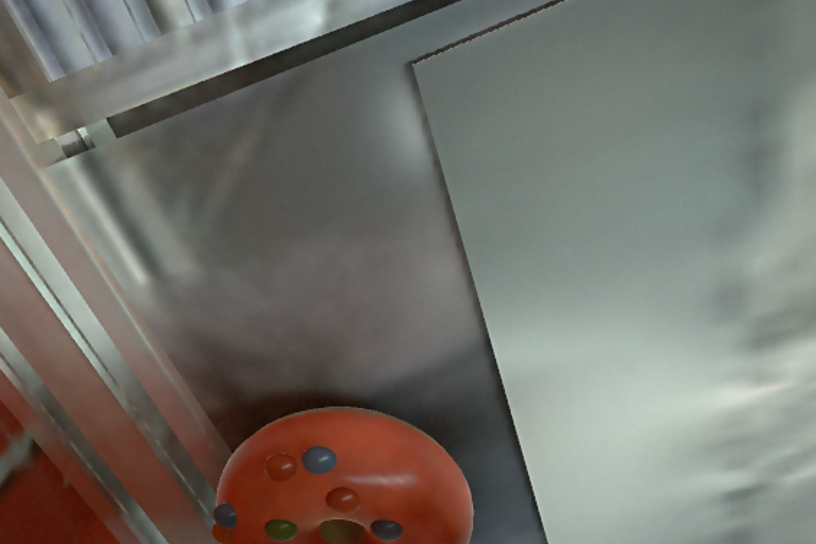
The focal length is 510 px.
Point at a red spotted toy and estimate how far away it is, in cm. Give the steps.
Location: (317, 514)
Edges: (214, 510), (473, 515)
Span in the image = √((473 - 214)² + (515 - 510)²) = 259 px
Actual span ≈ 6.4 cm
Depth = focal length × actual span / span in the image = 510 × 6.4 / 259 = 12.6 cm
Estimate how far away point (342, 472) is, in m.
0.115
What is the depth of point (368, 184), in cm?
10.8
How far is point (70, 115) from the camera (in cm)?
10.5
